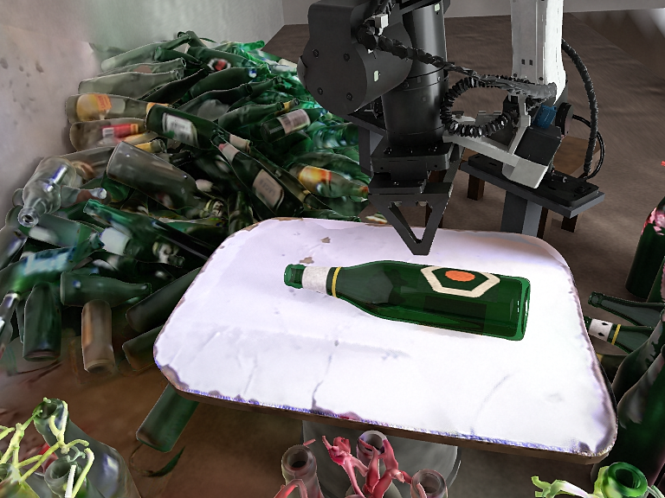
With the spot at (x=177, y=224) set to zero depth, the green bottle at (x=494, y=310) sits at -583 mm.
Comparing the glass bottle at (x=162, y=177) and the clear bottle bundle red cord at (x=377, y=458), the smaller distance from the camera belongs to the clear bottle bundle red cord.
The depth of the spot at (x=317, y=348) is 539 mm.
